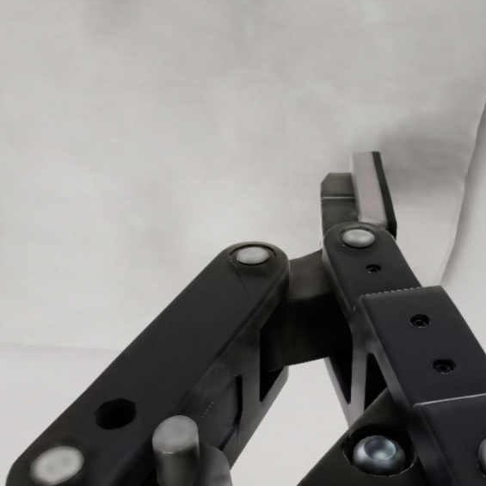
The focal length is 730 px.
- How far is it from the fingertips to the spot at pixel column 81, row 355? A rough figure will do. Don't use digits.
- fourteen centimetres
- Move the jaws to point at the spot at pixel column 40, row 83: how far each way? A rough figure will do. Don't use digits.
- nine centimetres left / three centimetres up
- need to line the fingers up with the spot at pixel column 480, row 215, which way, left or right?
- right
